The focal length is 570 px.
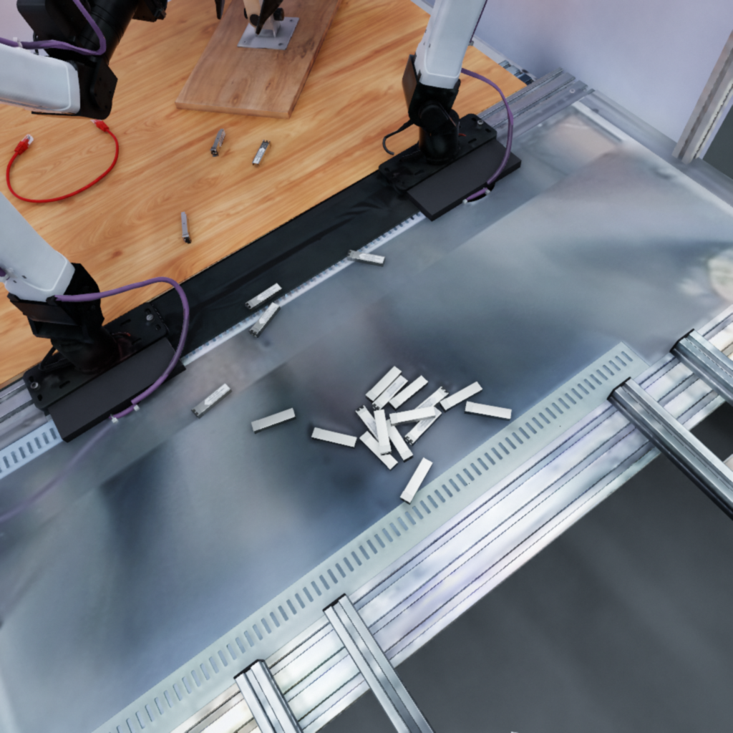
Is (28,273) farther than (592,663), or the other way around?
(592,663)

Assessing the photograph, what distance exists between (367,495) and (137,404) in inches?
13.36

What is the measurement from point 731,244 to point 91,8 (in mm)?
904

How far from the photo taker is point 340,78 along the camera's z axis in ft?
3.520

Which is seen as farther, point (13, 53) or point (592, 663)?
point (592, 663)

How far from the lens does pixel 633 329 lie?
76.9 centimetres

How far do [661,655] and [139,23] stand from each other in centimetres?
176.3

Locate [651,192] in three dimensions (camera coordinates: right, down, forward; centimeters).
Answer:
(43.6, -26.6, 87.7)

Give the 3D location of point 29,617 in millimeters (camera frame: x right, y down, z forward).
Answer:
(-389, 290, 662)

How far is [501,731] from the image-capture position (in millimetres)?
1210

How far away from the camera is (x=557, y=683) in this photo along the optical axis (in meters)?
1.241

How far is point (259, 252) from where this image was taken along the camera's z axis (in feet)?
2.909

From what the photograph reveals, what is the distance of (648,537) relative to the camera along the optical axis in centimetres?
136.5

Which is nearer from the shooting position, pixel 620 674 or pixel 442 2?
pixel 442 2

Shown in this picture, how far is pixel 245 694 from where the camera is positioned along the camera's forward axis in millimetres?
582

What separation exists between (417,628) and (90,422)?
0.491 meters

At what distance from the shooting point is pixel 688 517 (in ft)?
4.522
